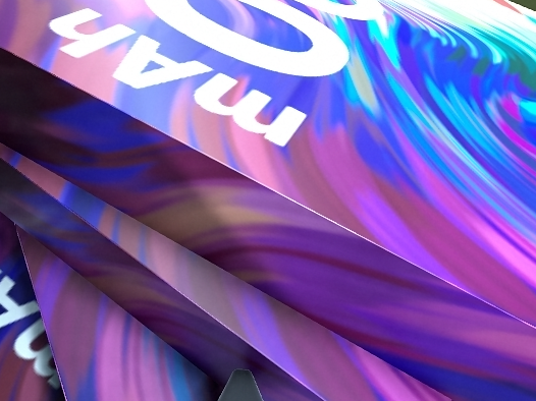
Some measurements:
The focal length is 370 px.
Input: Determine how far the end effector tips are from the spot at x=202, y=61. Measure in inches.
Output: 3.6 inches.
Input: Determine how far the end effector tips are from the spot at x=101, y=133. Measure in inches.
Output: 3.0 inches.
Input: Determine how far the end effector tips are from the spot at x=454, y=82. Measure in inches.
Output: 5.1 inches.
